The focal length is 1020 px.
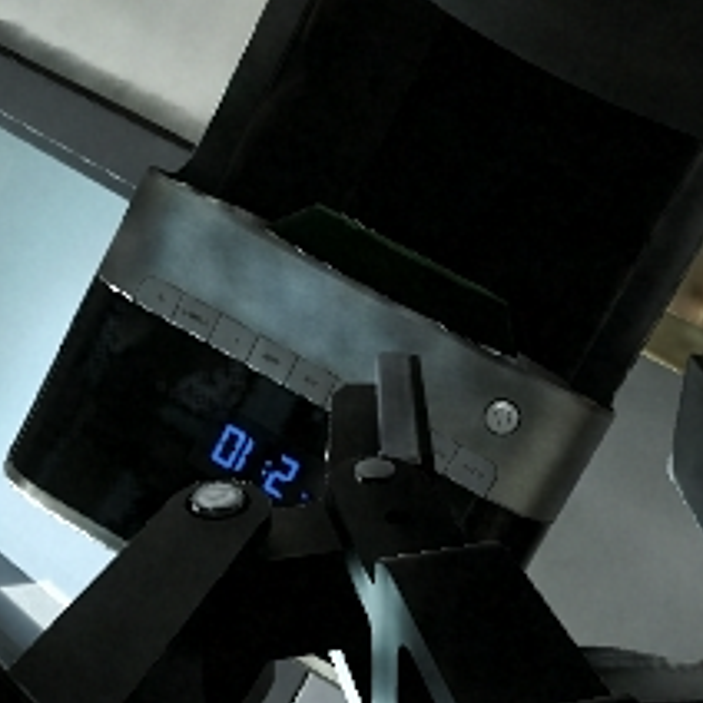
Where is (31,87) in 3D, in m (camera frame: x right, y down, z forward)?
(-0.310, -0.254, 0.979)

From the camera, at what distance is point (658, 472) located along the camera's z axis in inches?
23.85

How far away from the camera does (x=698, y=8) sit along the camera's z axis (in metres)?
0.15

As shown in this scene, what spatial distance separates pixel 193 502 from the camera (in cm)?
11.6

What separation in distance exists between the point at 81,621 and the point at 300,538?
2.8 cm

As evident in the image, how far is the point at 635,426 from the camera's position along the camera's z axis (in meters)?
0.61

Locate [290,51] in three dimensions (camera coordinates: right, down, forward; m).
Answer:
(-0.026, -0.125, 0.427)

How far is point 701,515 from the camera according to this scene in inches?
5.89

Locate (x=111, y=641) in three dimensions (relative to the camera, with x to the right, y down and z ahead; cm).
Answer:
(-2.2, 2.7, 9.4)

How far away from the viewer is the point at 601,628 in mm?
610

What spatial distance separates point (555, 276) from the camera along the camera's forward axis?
0.48 meters

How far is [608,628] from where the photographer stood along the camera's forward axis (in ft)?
2.00

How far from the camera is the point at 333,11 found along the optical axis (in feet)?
1.48
